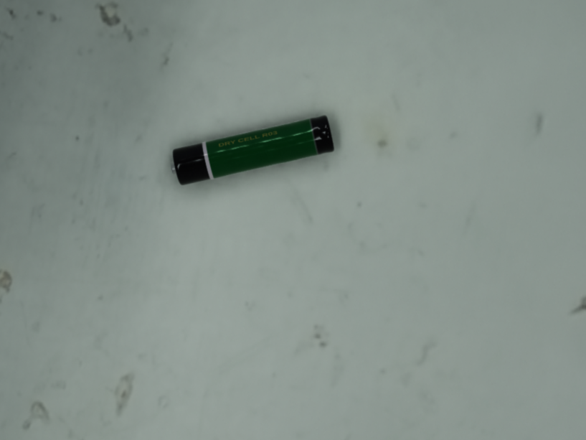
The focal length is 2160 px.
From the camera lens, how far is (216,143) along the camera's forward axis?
57.8cm

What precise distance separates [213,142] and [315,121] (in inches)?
1.11

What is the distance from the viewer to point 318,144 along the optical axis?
0.576 metres

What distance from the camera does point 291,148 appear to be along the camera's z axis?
57.6 centimetres

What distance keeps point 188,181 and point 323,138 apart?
38mm

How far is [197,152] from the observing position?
1.893ft

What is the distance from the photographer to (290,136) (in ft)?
1.888

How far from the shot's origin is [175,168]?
1.893 ft

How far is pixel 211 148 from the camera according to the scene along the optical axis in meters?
0.577

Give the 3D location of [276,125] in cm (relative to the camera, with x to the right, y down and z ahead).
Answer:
(-0.4, -2.5, 58.0)

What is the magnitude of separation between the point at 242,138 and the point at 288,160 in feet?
0.045

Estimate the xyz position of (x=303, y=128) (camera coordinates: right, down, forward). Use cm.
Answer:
(0.3, -2.4, 57.6)

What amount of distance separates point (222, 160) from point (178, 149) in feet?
0.042

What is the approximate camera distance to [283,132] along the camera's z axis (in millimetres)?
576

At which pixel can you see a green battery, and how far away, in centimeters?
[295, 147], 57.6 centimeters
